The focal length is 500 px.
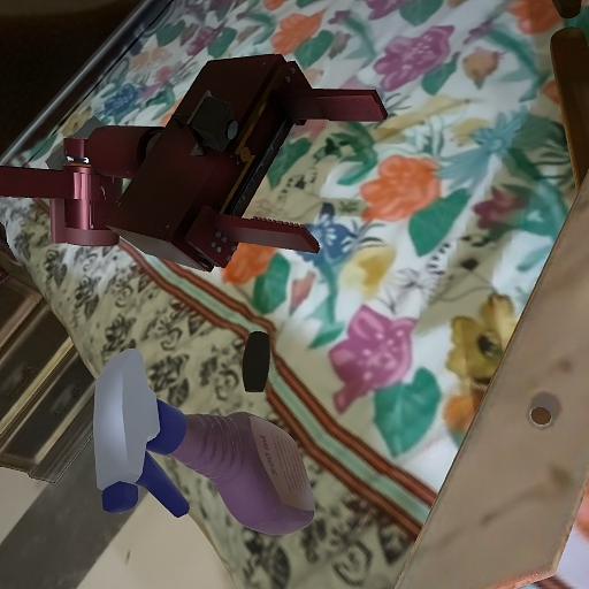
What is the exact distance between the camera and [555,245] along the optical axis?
0.614ft

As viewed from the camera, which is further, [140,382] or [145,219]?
[145,219]

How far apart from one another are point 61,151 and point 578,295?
110.2 cm

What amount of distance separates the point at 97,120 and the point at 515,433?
1094 mm

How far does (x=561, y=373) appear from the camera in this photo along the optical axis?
0.538ft

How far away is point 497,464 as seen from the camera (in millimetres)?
157

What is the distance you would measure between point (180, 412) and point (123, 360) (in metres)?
0.053

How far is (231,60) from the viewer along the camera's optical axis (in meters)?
0.389

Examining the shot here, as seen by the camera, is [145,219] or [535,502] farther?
[145,219]

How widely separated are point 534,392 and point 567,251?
0.056 m

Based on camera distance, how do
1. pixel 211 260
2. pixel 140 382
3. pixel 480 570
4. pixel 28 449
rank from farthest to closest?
pixel 28 449
pixel 211 260
pixel 140 382
pixel 480 570

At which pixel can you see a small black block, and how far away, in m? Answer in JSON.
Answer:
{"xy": [251, 362], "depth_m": 0.542}

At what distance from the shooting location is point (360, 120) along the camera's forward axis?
32.9cm

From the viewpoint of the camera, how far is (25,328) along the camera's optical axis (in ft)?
3.494

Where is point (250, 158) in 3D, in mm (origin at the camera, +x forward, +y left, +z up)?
(350, 31, 96)

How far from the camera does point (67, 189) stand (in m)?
0.470

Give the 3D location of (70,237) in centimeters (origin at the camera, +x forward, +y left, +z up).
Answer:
(48.9, 21.9, 5.6)

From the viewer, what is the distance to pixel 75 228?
486 millimetres

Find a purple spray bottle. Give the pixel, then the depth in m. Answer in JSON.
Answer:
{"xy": [274, 473], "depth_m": 0.404}
